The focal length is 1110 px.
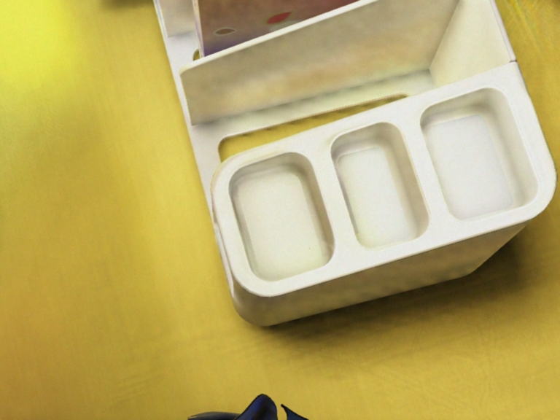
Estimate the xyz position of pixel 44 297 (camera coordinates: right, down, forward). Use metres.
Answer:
(-0.194, 0.072, 0.912)

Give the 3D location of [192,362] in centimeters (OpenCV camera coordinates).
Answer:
(-7.1, 12.4, 89.9)

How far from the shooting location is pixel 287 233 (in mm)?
806

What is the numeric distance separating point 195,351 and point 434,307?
0.200m

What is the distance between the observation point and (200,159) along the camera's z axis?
94.1 cm

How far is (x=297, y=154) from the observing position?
79.5cm

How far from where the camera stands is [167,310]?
91.1 centimetres

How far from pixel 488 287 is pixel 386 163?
0.177 metres

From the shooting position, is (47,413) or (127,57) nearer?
(47,413)

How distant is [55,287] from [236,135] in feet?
0.653

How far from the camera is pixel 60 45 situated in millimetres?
975

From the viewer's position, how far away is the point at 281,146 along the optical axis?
2.607ft

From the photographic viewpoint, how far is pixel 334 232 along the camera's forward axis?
77.3 cm

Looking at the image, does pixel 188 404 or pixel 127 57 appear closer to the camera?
pixel 188 404

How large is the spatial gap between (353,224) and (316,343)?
150mm

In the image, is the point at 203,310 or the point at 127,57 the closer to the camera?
the point at 203,310

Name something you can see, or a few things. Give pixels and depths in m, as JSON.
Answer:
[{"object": "white book rack", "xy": [466, 148], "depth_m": 0.793}]

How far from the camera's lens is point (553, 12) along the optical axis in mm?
991
